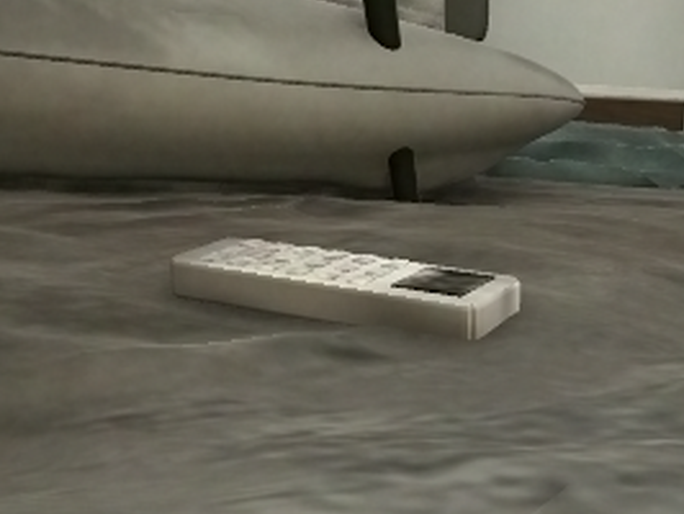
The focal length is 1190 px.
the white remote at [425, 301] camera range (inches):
16.7
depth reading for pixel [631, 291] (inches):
19.0
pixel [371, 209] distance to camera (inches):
28.2
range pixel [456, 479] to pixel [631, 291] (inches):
9.4
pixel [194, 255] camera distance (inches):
19.3
